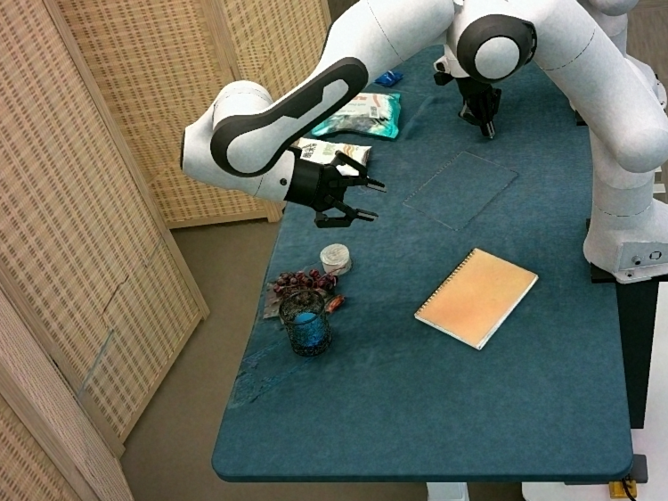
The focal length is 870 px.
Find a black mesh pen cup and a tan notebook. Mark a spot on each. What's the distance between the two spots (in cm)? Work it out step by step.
Black mesh pen cup: pixel (311, 351), depth ~ 166.5 cm
Tan notebook: pixel (456, 308), depth ~ 168.3 cm
Offset in the image plane ~ 29.0 cm
Depth offset = 168.3 - 166.5 = 1.8 cm
Straight-line distance = sqrt(offset in the image plane**2 + depth offset**2) = sqrt(29.0**2 + 1.8**2) = 29.1 cm
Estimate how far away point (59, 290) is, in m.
2.130
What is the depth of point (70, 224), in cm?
213.2
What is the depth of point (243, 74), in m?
2.720
